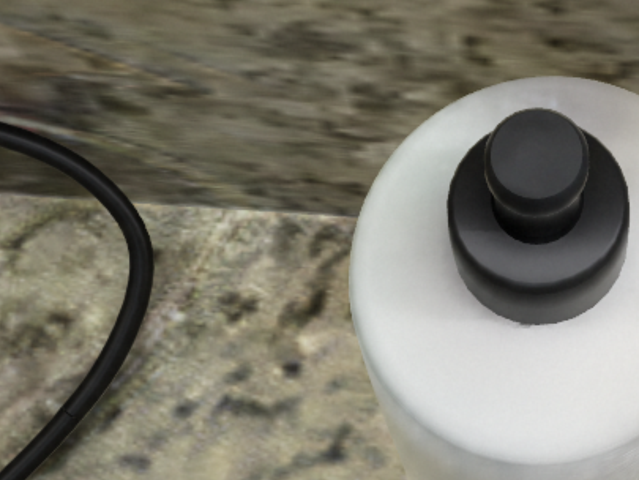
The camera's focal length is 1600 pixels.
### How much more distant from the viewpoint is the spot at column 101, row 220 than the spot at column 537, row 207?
about 24.2 centimeters

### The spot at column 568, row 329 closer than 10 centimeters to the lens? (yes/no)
no

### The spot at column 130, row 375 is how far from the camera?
about 44.4 centimeters

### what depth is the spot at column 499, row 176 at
about 22.1 centimeters

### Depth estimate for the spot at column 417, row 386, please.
about 25.1 centimeters

